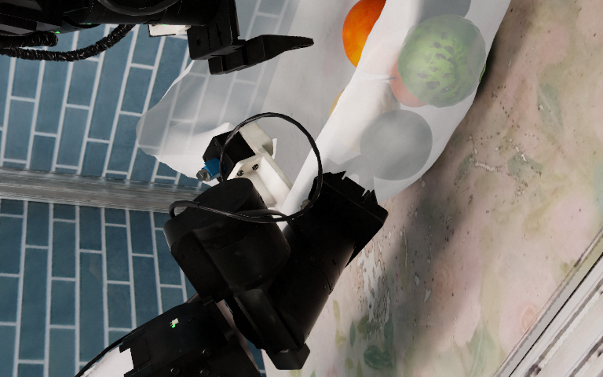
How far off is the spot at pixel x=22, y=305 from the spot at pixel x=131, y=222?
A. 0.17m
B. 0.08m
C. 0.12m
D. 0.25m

D

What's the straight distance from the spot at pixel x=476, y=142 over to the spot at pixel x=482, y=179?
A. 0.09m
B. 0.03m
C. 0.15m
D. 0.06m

B

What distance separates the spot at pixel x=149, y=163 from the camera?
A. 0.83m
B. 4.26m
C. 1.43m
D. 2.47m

C

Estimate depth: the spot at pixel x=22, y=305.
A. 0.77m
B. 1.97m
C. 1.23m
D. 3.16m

C

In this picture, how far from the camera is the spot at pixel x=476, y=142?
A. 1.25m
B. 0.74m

B

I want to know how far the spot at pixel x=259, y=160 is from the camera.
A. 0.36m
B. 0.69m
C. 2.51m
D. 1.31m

B

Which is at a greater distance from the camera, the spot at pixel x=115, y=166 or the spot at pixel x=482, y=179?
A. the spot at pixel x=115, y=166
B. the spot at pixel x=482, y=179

A

